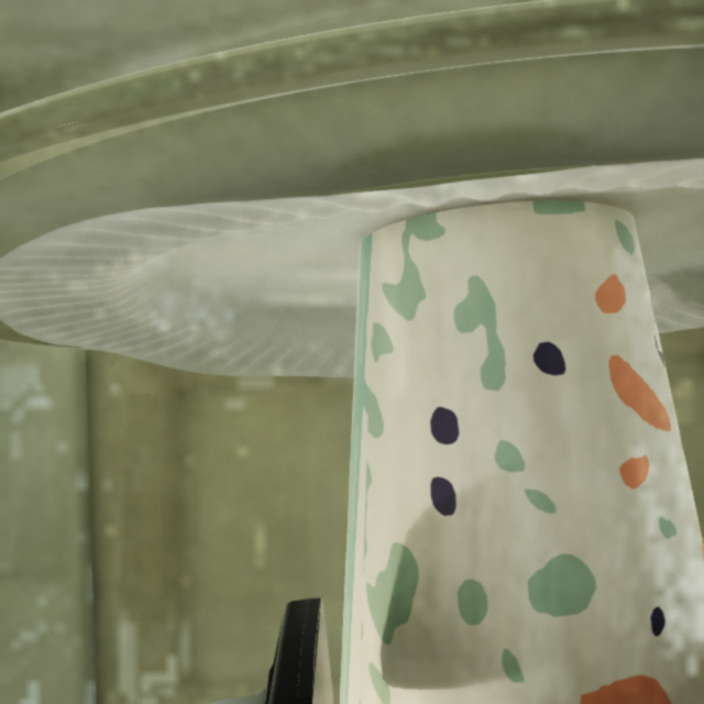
[request] right shift needed to reach the spot at (151,697)? Yes or no?
[reply] No
[request] Check whether the spot at (39,320) lies right of the TCP. Yes or no?
[reply] No
[request] Advance the TCP 34 centimetres along its approach direction: would it remain short of the spot at (151,697)? Yes or no?
[reply] No
[request] What left-right and up-down translation of the end effector aligns it with the spot at (235,634), leaving depth alone (centimeters)?
[reply] Left by 9.1 centimetres, then down by 11.0 centimetres
[request] Depth of the spot at (39,320) from the viewer (centimeters)?
[reply] Approximately 20.0 centimetres
